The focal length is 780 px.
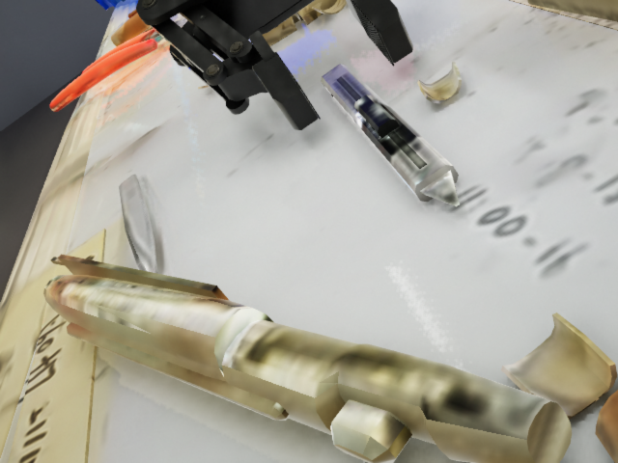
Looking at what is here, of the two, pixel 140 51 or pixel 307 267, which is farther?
pixel 140 51

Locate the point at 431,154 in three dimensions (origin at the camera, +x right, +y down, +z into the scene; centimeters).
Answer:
(2.8, -1.7, 17.6)

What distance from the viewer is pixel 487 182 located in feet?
0.538

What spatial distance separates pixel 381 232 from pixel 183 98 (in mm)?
248

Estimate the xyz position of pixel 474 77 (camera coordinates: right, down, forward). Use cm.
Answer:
(4.4, -4.1, 20.9)

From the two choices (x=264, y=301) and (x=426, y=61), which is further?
(x=426, y=61)

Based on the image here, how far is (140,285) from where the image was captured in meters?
0.176

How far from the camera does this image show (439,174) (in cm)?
16.9

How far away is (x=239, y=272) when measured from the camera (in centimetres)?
20.0

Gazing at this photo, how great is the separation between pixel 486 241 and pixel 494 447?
6.2cm

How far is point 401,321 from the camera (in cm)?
14.4

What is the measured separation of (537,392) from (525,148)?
0.232 ft

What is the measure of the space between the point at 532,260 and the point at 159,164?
0.219 metres

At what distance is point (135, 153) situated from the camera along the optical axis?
367 millimetres

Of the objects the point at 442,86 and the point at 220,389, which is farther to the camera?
the point at 442,86

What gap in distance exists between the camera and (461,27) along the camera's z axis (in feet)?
0.803

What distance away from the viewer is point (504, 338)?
124 mm
